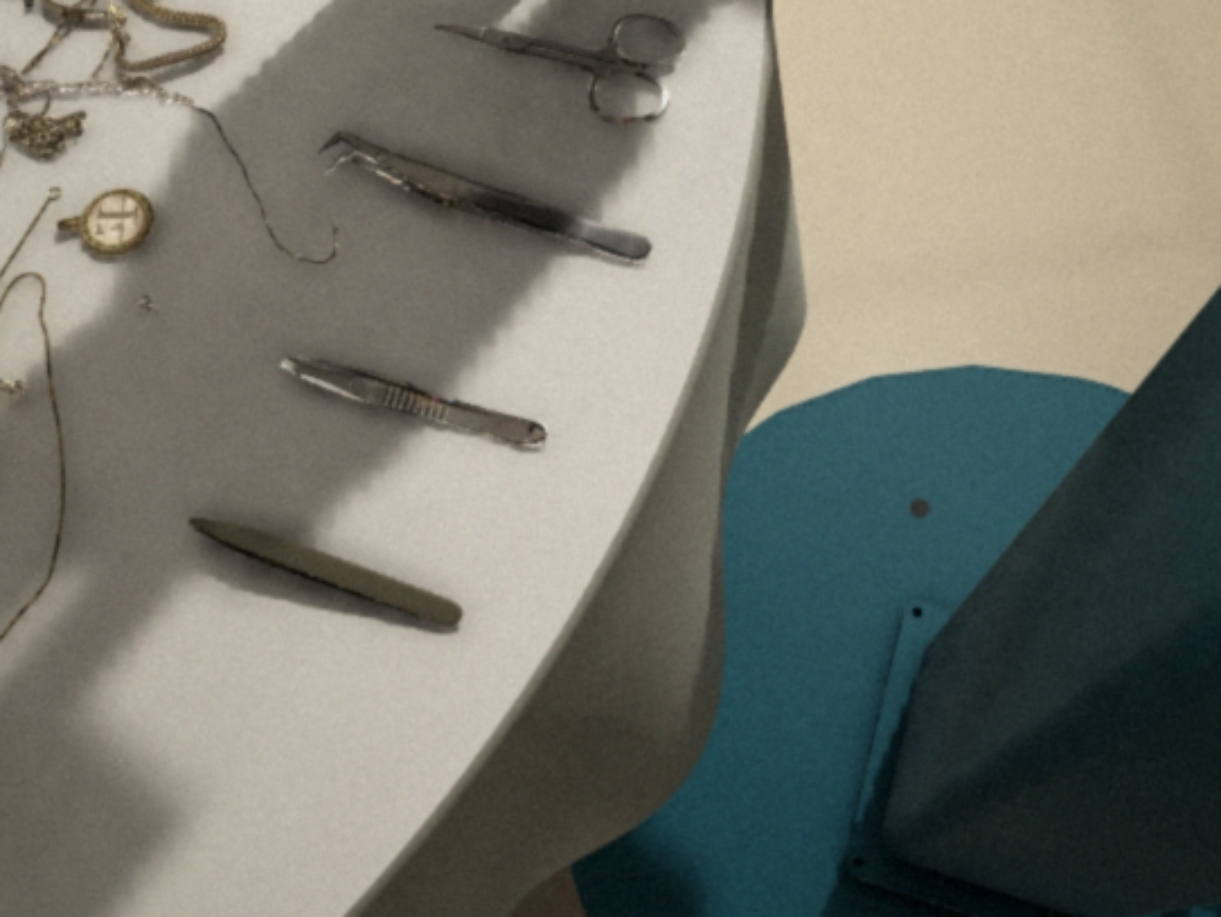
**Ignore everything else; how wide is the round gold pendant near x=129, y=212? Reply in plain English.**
Somewhere near 1 inch.

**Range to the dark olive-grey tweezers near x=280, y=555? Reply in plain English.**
About 16 inches from the camera.

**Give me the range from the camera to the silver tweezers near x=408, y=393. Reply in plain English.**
I'd say 17 inches.

